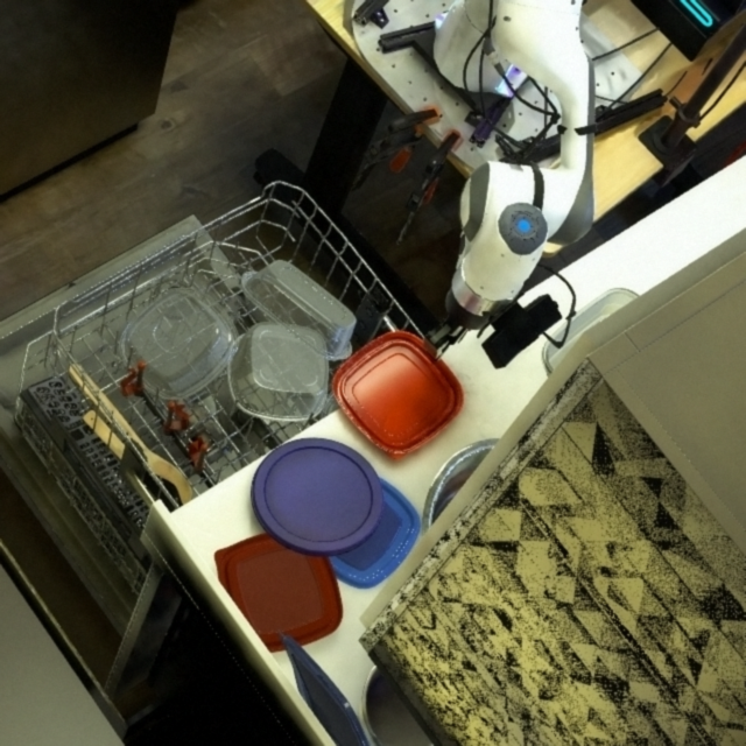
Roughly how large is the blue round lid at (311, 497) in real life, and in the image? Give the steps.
Actual size ≈ 18.9 cm
Endpoints: (250, 497), (383, 497)
Size in pixels = 383 − 250 = 133 px
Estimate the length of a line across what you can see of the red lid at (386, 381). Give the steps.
Actual size ≈ 17.1 cm
Endpoints: (357, 352), (439, 433)
Size in pixels = √((439 − 357)² + (433 − 352)²) = 115 px
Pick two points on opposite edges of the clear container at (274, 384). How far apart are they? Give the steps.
Actual size ≈ 14.4 cm
Endpoints: (261, 418), (294, 338)
Size in pixels = √((294 − 261)² + (418 − 338)²) = 87 px
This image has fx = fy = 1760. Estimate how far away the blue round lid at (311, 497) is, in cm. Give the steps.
Distance from the camera = focal length × actual size / size in pixels = 1760 × 18.9 / 133 = 250.1 cm
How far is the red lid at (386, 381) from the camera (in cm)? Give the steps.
Distance from the camera = focal length × actual size / size in pixels = 1760 × 17.1 / 115 = 261.7 cm
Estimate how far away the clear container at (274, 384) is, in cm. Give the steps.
Distance from the camera = focal length × actual size / size in pixels = 1760 × 14.4 / 87 = 291.3 cm
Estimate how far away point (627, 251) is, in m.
2.812
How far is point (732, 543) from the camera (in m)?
1.275
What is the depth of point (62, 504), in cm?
317.6
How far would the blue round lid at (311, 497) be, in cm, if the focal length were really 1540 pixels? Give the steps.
Distance from the camera = focal length × actual size / size in pixels = 1540 × 18.9 / 133 = 218.8 cm
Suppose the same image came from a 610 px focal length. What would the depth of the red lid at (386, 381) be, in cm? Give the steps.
Distance from the camera = focal length × actual size / size in pixels = 610 × 17.1 / 115 = 90.7 cm
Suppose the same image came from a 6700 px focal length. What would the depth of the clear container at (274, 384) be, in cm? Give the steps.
Distance from the camera = focal length × actual size / size in pixels = 6700 × 14.4 / 87 = 1109.0 cm
